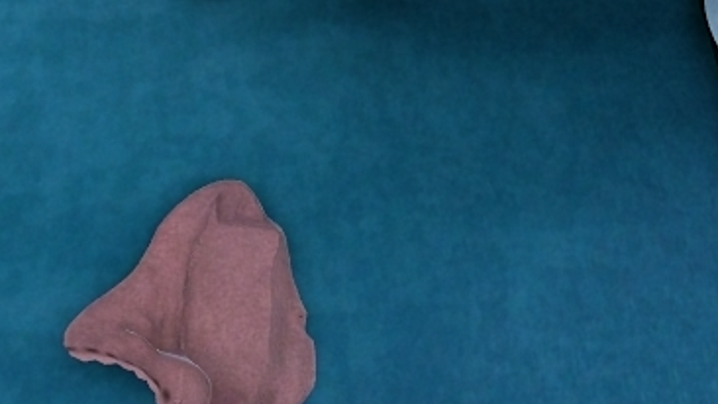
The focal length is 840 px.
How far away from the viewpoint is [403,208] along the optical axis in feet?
1.840

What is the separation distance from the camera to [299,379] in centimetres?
51.5

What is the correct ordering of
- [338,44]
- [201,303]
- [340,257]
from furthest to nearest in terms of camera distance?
[338,44], [340,257], [201,303]

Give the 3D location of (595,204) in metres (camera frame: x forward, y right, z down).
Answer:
(0.589, 0.165, 0.002)

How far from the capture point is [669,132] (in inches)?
24.25

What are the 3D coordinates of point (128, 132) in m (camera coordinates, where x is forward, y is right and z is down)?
(0.538, -0.148, -0.045)

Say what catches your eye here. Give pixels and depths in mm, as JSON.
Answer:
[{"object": "reddish cloth", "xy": [214, 306], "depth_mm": 509}]

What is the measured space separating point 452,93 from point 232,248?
0.191 m

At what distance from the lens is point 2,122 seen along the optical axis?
523 millimetres

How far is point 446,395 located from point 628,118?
243 mm

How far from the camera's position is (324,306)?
0.534m

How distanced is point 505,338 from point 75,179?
29.4cm

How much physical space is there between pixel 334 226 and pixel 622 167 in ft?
0.701

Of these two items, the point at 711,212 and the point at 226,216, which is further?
the point at 711,212

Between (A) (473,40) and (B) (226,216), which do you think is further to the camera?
(A) (473,40)

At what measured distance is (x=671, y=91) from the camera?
2.051ft

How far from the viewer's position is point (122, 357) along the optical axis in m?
0.459

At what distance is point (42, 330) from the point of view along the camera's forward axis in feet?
1.629
